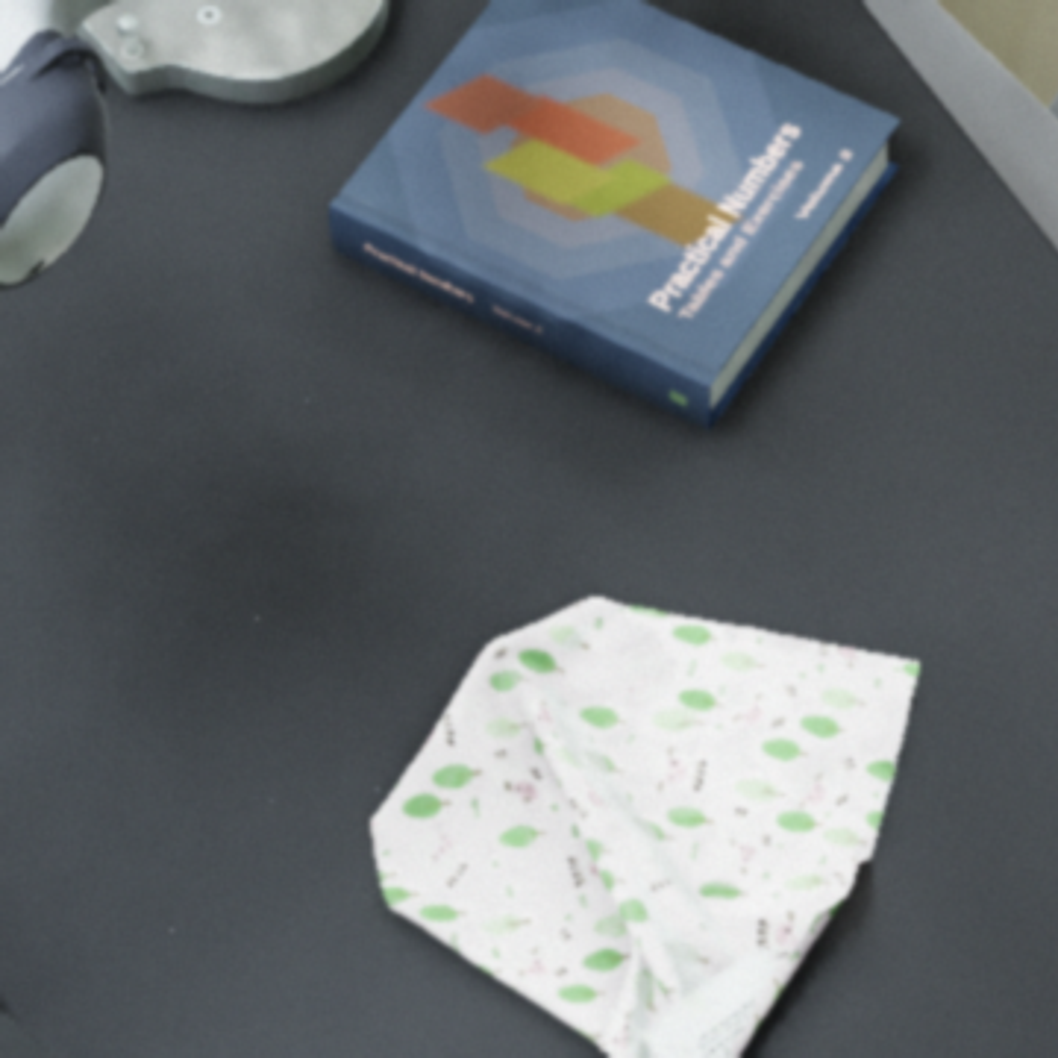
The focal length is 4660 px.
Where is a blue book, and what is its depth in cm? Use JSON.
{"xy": [592, 233], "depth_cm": 248.4}
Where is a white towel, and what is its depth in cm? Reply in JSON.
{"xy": [709, 789], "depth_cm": 234.5}
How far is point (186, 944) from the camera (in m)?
2.288
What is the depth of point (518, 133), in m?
2.520
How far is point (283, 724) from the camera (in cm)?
235.9
